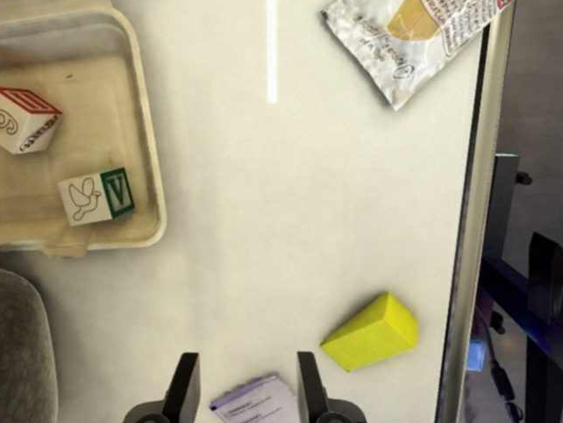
Q: What's the gripper-frame vertical offset between the gripper's line and the packet @ [425, 10], in cm? Format: JSON Positive means down.
A: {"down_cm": -17.2}
Q: Is the gripper going to be short of the packet @ [425, 10] even after moving 9 cm in the direction it points? Format: JSON
A: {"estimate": false}
Q: how far to the letter block @ [90, 192] from the fingertips
Give it in cm. Format: JSON
A: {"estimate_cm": 14.6}
Q: what in-plane offset gets the end effector aligned with point [90, 165] in the wrist cam view
Give it in cm. Format: JSON Positive means right and down.
A: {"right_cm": -11.5, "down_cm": -8.7}
Q: Project the fingertip-to-point [90, 165] vector onto the approach axis: how long is it, in cm? Format: JSON
A: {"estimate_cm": 10.7}
Q: Which direction, left or right, aligns the end effector with the packet @ [425, 10]? Format: JSON
A: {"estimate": "right"}
